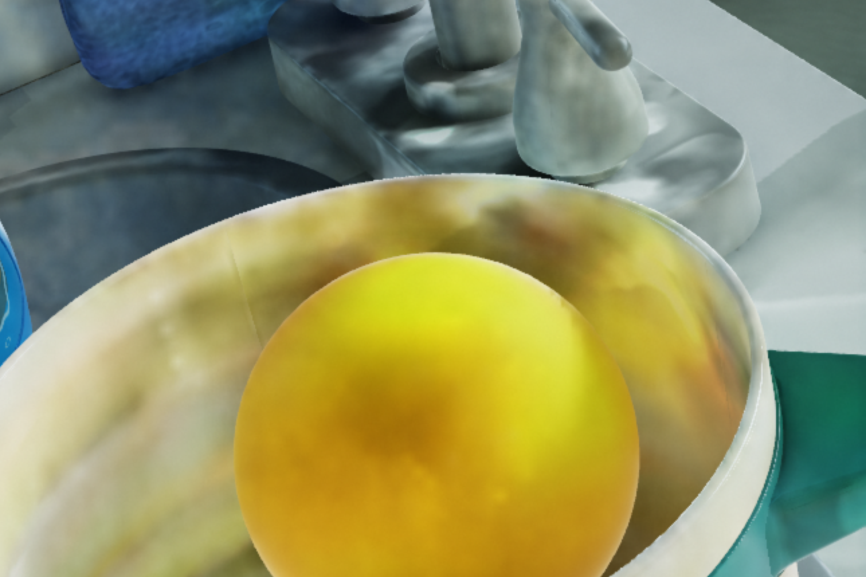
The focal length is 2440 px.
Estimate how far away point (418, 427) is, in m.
0.352
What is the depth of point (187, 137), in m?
0.607
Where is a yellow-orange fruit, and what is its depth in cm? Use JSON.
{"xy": [391, 486], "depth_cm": 35.2}
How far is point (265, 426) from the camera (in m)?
0.366
